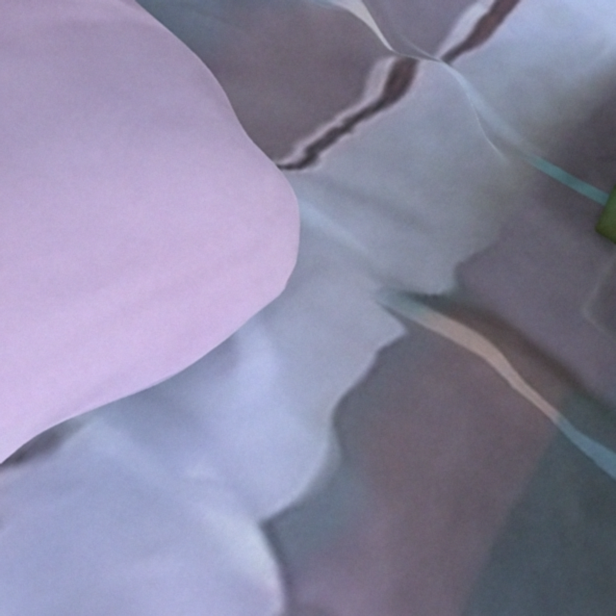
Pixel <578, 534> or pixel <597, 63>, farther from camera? Pixel <597, 63>
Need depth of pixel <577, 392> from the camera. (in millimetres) 122 millimeters
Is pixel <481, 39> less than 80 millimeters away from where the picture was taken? No
